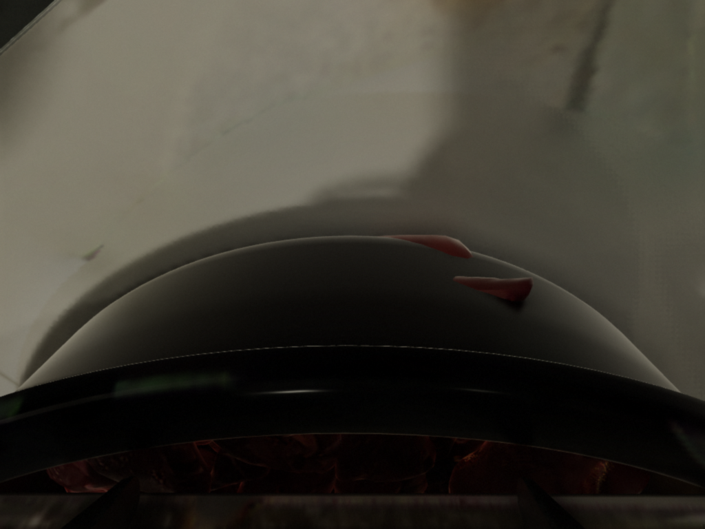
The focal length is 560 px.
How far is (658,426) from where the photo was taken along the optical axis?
11.9cm

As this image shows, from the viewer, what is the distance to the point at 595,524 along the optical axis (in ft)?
0.42

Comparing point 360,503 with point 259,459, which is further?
point 259,459

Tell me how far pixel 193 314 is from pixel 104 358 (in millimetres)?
29

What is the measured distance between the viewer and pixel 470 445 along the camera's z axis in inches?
9.63

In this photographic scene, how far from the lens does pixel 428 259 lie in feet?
0.65

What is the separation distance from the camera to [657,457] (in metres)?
0.12

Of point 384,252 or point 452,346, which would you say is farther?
point 384,252

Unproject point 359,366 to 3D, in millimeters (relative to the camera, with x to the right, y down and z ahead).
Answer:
(1, 21, 114)

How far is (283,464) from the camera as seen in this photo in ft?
0.74

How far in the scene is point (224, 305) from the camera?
6.80 inches

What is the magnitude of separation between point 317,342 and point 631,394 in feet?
0.24

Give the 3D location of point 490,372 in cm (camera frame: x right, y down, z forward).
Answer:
(2.8, 2.2, 11.6)

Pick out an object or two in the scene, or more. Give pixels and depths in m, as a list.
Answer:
- round black container (268,333): 0.154 m

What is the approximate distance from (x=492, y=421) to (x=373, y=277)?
0.07 m

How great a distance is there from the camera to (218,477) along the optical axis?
0.24m

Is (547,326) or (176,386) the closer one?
(176,386)

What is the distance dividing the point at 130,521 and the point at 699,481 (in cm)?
12.9
